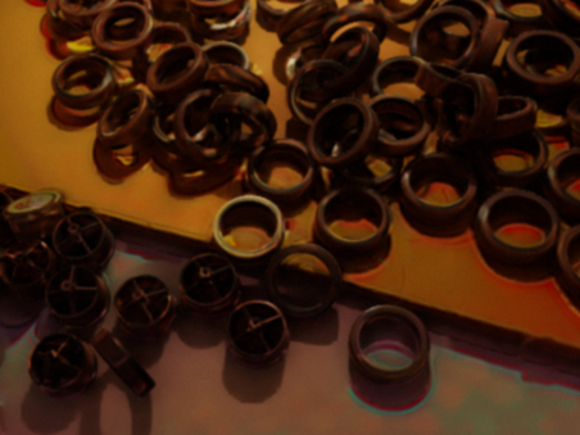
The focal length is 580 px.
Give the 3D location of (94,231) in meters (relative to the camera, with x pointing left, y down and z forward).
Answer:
(0.096, 0.008, 0.270)

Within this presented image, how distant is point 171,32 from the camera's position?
33.1 cm

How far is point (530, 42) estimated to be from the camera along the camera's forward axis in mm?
303

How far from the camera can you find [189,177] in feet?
0.94

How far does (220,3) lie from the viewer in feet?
1.03

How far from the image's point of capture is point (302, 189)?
27.3cm

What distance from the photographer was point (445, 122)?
29.0 centimetres

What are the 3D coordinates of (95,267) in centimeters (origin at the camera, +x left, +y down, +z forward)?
(9.5, 2.5, 26.9)

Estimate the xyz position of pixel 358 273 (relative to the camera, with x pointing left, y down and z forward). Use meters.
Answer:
(-0.028, 0.027, 0.261)

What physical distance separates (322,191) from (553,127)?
0.11 m

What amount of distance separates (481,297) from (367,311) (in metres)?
0.05

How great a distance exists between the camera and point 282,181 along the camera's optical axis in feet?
0.94

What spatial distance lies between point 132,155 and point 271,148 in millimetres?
71

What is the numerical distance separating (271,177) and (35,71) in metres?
0.15

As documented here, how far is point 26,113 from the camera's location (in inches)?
12.17

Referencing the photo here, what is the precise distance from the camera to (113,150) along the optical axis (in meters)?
0.30

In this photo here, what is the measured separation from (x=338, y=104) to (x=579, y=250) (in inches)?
4.81

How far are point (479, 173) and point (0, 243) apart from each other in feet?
0.76
